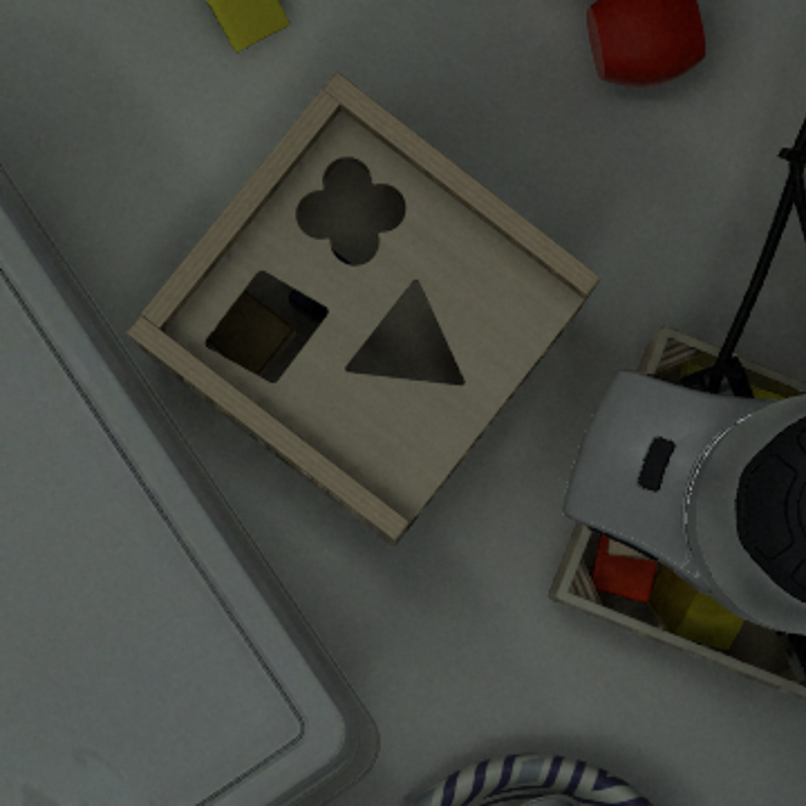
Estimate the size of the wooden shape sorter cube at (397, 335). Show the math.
Actual span ≈ 14.1 cm
Opposite edges: (229, 203), (498, 414)
Apparent span = sqrt((498 - 229)^2 + (414 - 203)^2) = 342 px
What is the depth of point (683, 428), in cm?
109.7
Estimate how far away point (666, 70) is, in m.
1.294
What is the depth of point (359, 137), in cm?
118.2
